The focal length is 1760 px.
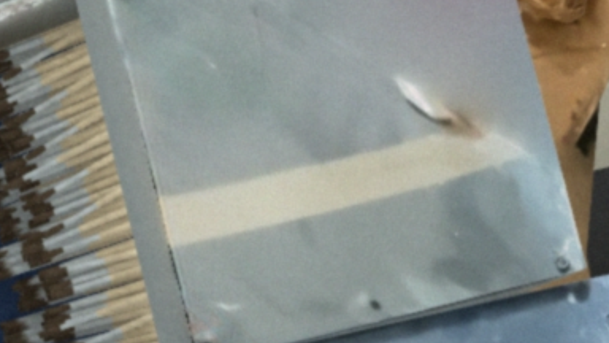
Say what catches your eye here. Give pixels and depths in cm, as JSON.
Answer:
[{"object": "brush", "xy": [46, 81], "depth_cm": 126.2}, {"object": "grey cylinder", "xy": [35, 15], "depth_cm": 124.5}]

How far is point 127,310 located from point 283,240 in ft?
1.276

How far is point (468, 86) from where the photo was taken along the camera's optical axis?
0.901 meters

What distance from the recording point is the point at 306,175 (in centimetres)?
87.6

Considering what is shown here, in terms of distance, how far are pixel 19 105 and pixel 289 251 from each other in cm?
45.5

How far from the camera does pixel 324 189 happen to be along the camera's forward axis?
0.877 metres

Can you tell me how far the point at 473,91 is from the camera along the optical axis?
0.901 meters

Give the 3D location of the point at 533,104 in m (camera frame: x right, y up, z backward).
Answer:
(0.118, 0.035, -0.907)

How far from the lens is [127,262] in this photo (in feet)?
4.072

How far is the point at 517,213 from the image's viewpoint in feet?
2.937

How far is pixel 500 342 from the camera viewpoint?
34.92 inches

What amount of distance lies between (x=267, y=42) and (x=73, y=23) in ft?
1.435

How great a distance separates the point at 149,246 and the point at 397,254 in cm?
13.2

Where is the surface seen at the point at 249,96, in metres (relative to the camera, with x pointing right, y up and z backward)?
(-0.027, 0.038, -0.877)

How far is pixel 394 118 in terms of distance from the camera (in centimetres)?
89.0
